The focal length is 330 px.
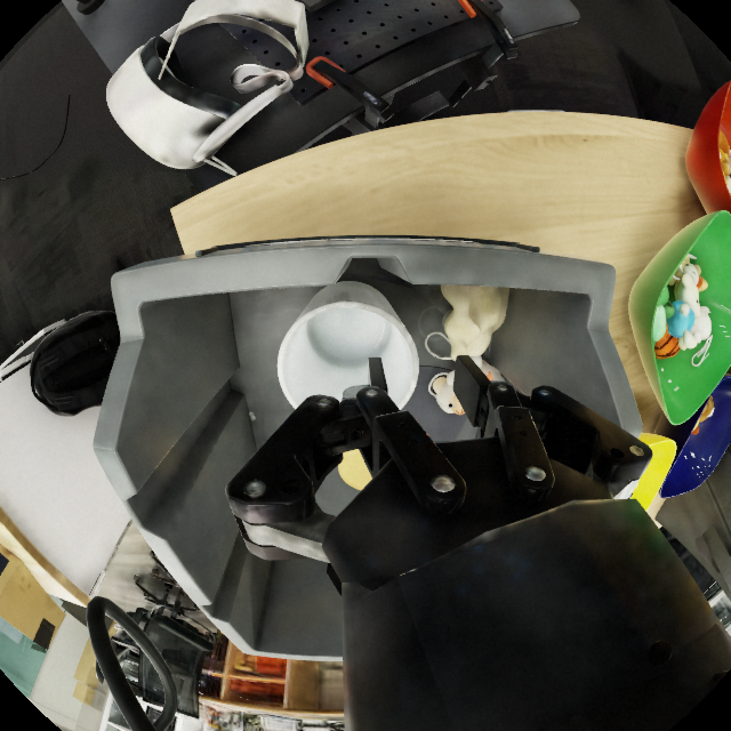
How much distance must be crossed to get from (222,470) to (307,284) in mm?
167

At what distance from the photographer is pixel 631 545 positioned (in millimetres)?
32

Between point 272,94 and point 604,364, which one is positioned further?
point 272,94

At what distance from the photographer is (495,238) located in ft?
0.807

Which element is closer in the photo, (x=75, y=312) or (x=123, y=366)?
(x=123, y=366)

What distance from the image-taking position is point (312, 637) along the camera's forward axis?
242mm

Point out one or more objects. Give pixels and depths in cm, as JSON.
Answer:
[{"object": "headset", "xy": [139, 107], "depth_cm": 19.5}, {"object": "cream plush toy", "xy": [479, 320], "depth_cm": 23.0}]

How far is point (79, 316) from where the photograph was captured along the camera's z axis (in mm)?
968

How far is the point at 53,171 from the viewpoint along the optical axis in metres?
0.802

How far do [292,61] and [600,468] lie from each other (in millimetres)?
437

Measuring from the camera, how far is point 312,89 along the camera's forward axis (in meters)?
0.265

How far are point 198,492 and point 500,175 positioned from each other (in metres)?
0.330

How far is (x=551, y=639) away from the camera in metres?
0.024

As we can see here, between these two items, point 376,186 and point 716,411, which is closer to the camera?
point 376,186

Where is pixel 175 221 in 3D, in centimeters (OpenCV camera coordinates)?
(-16.2, -12.3, 22.7)

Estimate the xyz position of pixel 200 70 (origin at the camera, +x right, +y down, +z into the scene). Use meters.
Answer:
(-0.202, -0.361, 0.247)

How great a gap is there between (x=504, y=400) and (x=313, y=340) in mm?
171

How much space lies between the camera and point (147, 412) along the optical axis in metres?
0.141
